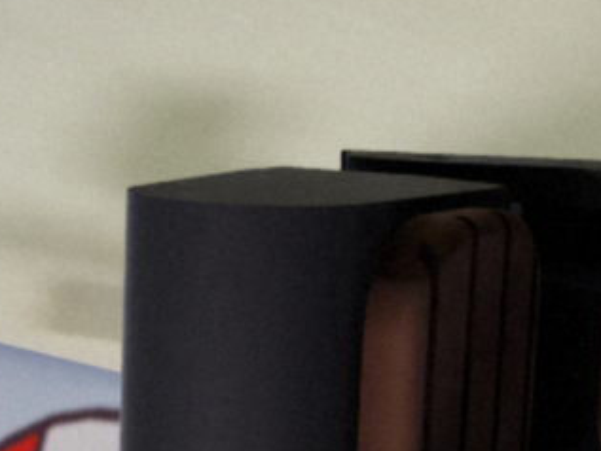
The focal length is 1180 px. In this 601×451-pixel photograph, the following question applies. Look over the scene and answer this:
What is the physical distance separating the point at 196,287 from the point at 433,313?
1.1 centimetres

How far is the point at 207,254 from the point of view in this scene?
48 mm

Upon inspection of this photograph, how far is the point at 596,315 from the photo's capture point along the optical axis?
7.0 centimetres

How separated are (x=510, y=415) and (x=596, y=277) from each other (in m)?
0.017

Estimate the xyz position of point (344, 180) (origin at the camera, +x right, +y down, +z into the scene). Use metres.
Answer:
(0.002, -0.002, 0.064)

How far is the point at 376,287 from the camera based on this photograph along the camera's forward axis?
5.2 centimetres

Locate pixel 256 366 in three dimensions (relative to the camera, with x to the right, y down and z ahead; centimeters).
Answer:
(-0.2, 0.6, 4.8)

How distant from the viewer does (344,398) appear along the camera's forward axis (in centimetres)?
5.1

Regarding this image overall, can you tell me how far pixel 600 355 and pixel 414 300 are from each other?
2.3cm

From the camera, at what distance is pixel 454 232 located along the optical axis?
0.053 meters

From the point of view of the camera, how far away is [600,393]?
0.070 m

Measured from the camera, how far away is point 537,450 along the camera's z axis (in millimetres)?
73

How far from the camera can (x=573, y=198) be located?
0.233ft

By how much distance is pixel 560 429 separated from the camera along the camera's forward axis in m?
0.072

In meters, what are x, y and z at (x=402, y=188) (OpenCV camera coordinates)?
(0.005, -0.002, 0.060)

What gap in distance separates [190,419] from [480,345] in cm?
1.5
